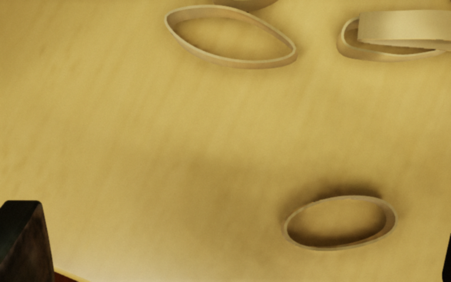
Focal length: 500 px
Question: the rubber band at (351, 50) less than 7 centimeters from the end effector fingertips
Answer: no

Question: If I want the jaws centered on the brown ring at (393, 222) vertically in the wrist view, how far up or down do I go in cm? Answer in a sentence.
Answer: The vertical component of the brown ring at (393, 222)'s offset from the gripper axis, in the wrist image, is 6.6 centimeters down.

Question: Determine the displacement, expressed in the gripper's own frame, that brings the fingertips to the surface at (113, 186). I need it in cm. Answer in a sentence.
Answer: Measured from the fingertips in the gripper's own frame, the surface at (113, 186) lies 5.9 centimeters left, 5.8 centimeters down and 10.9 centimeters forward.

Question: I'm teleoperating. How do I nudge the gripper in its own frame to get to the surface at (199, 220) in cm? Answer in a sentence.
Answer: Relative to the gripper's fingertips, the surface at (199, 220) is positioned 1.7 centimeters left, 7.1 centimeters down and 10.1 centimeters forward.

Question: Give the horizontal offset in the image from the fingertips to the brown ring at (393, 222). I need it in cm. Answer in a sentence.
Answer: The left/right gap between the gripper fingers and the brown ring at (393, 222) measures 7.2 centimeters right.

